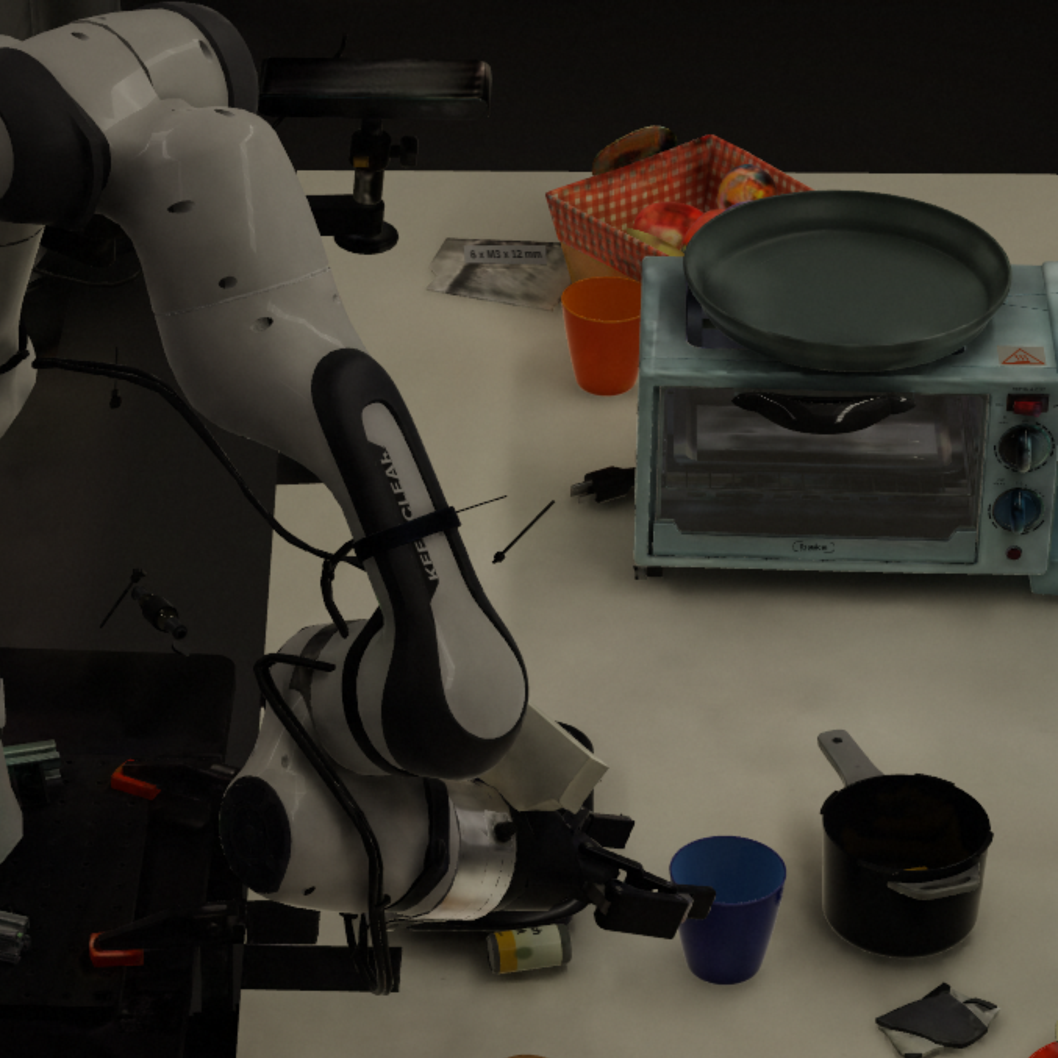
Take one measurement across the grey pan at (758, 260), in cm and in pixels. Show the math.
Physical size ≈ 24.5 cm
Edges: (688, 281), (1010, 281)
Apparent size = 1010 − 688 = 322 px
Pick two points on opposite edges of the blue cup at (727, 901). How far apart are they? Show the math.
Physical size ≈ 10.1 cm
Edges: (727, 836), (727, 986)
Apparent size = 986 − 836 = 150 px
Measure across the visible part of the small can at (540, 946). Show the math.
Physical size ≈ 5.6 cm
Edges: (487, 954), (570, 942)
Apparent size = √((570 − 487)² + (954 − 942)²) = 84 px
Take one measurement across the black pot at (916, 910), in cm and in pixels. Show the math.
Physical size ≈ 11.4 cm
Edges: (822, 845), (992, 840)
Apparent size = √((992 − 822)² + (845 − 840)²) = 170 px
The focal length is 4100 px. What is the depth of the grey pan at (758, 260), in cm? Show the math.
Depth = focal length × physical size / apparent size = 4100 × 24.5 / 322 = 312.0 cm
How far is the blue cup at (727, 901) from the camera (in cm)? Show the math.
Depth = focal length × physical size / apparent size = 4100 × 10.1 / 150 = 276.1 cm
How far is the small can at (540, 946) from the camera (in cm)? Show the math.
Depth = focal length × physical size / apparent size = 4100 × 5.6 / 84 = 273.3 cm
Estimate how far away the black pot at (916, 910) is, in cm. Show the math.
Depth = focal length × physical size / apparent size = 4100 × 11.4 / 170 = 274.9 cm
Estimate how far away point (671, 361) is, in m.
3.073
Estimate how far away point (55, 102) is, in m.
2.424
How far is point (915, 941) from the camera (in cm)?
277.1
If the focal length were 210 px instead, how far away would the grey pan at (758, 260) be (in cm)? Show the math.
Depth = focal length × physical size / apparent size = 210 × 24.5 / 322 = 16.0 cm
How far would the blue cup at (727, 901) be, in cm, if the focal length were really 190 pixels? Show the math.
Depth = focal length × physical size / apparent size = 190 × 10.1 / 150 = 12.8 cm
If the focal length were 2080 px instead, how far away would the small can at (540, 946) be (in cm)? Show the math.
Depth = focal length × physical size / apparent size = 2080 × 5.6 / 84 = 138.7 cm
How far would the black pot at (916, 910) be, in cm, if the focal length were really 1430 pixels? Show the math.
Depth = focal length × physical size / apparent size = 1430 × 11.4 / 170 = 95.9 cm
